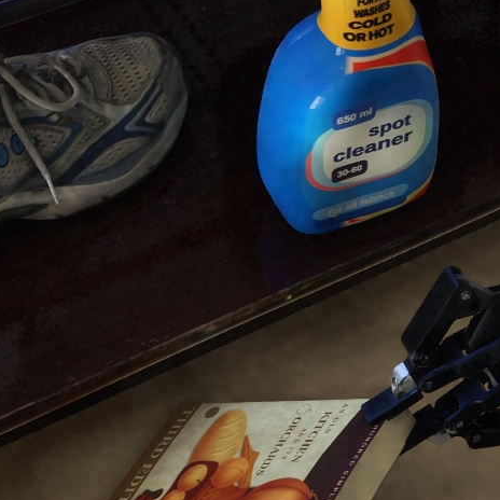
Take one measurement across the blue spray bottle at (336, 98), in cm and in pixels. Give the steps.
Actual span ≈ 11.3 cm
Edges: (262, 98), (438, 98)
Apparent span = 438 - 262 = 176 px
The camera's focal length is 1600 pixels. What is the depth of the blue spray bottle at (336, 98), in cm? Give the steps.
Distance = focal length * actual span / apparent span = 1600 * 11.3 / 176 = 102.7 cm
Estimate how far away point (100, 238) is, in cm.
107.2
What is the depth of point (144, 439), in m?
1.122
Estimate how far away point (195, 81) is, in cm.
116.4
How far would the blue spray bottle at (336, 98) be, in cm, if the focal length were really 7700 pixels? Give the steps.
Distance = focal length * actual span / apparent span = 7700 * 11.3 / 176 = 494.4 cm
